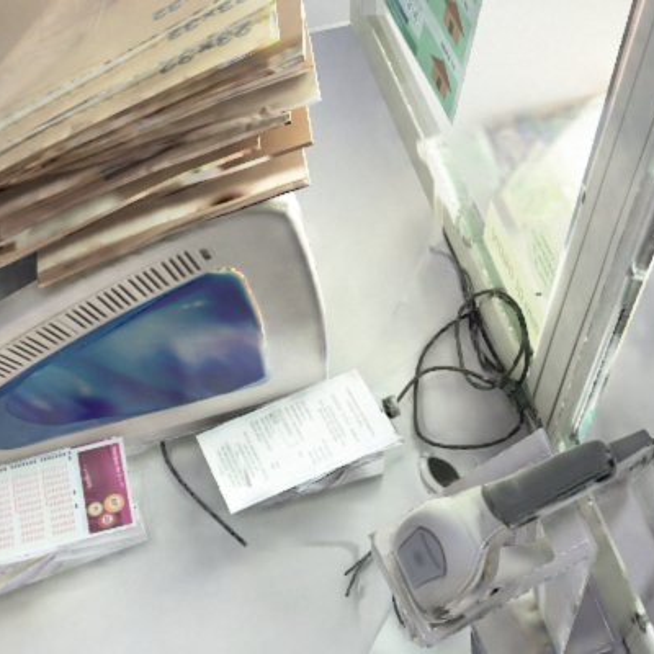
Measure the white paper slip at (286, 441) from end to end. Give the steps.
True span ≈ 15.4 cm
Endpoints: (214, 474), (375, 403)
Span in the image = √((375 − 214)² + (474 − 403)²) = 176 px
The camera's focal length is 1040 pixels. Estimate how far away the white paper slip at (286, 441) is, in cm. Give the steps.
Depth = focal length × true span / span in the image = 1040 × 15.4 / 176 = 91.0 cm
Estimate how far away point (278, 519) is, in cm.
92.7
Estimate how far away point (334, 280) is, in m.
1.073
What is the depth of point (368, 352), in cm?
102.3
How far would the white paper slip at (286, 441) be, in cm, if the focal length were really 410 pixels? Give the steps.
Depth = focal length × true span / span in the image = 410 × 15.4 / 176 = 35.9 cm
